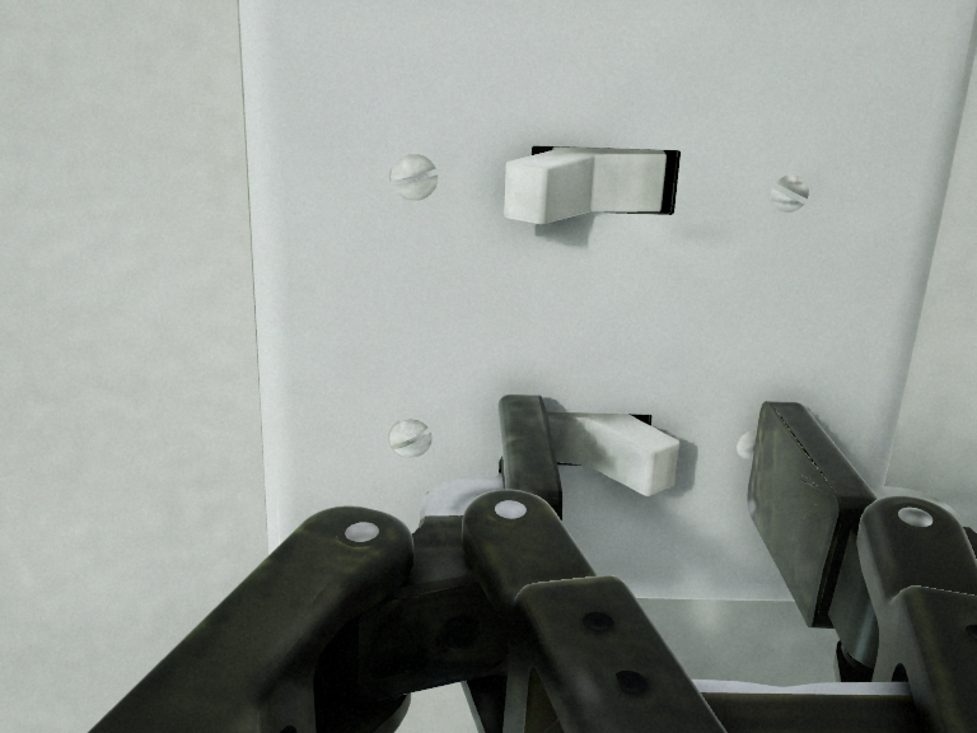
**Question:** Is the target, pixel (x=178, y=407), left or right of where the fingers are?
**Answer:** left

**Question:** Robot, how far forward along the tool axis is pixel (x=213, y=120) from your fingertips, in cm? Leave out the unit.
**Answer:** 0.5

**Question:** What's the left-right, up-down, front-back correction to get the jaws on pixel (x=893, y=477), in cm? Leave out the unit. Positive means right and up and forward.
**Answer:** (+4.8, -1.0, +0.5)

**Question:** Sideways move to line up with pixel (x=213, y=120), please. (Unit: cm) Leave out the unit. Use signs: + is right.
**Answer:** -7.1

**Question:** How far forward, along the gripper's axis, is pixel (x=178, y=407) from the tips of the jaws, in cm? Leave out the unit.
**Answer:** 0.5

